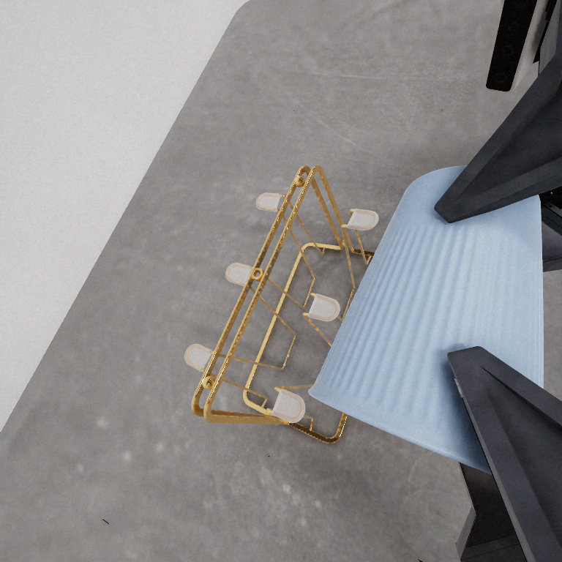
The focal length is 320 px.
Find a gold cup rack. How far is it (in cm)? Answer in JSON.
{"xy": [287, 409], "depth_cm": 23.2}
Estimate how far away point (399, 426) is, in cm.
9.1
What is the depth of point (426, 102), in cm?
47.2
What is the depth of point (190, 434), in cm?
40.6
